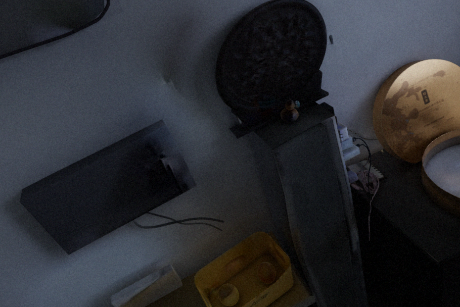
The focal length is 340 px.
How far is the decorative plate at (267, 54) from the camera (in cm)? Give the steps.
True size ≈ 34.5 cm
Edge pixels: (216, 87), (326, 34)
Size in pixels = √((326 − 216)² + (87 − 34)²) = 122 px
Depth = focal length × true size / size in pixels = 340 × 34.5 / 122 = 96.1 cm
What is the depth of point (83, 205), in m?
1.012
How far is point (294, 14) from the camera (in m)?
0.924
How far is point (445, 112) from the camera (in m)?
1.155
